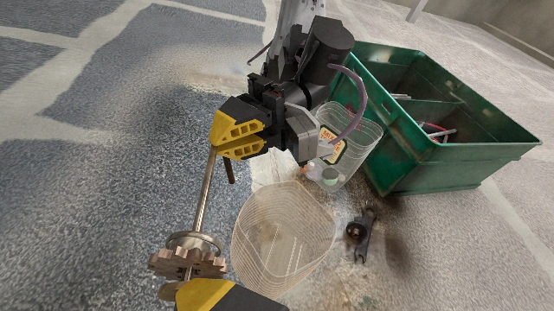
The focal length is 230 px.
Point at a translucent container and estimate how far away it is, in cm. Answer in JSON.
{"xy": [280, 212], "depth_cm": 42.4}
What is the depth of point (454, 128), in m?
0.708
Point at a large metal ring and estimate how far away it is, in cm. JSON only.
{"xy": [203, 237], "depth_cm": 19.1}
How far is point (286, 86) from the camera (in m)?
0.325
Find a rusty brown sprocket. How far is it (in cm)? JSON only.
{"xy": [168, 261], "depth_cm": 16.7}
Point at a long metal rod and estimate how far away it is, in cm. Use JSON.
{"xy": [197, 226], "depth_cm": 20.0}
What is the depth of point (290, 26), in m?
0.375
